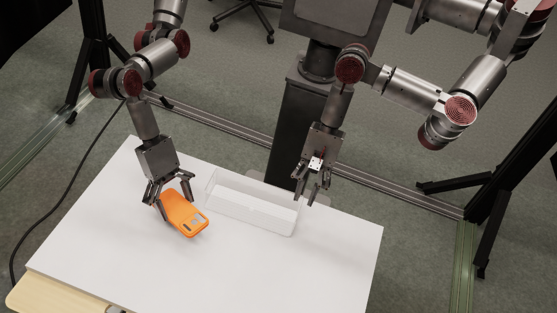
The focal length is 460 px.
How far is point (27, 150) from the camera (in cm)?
213.6
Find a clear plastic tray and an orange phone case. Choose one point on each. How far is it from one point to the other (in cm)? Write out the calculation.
Clear plastic tray: at (277, 212), depth ≈ 128.3 cm
Orange phone case: at (180, 210), depth ≈ 117.7 cm
Difference across the image ≈ 25.6 cm
Depth difference = 128.3 − 117.7 = 10.6 cm
Distance = √(difference across the image² + depth difference²) = √(25.6² + 10.6²) = 27.7 cm
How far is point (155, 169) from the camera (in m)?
1.080
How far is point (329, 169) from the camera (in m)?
1.097
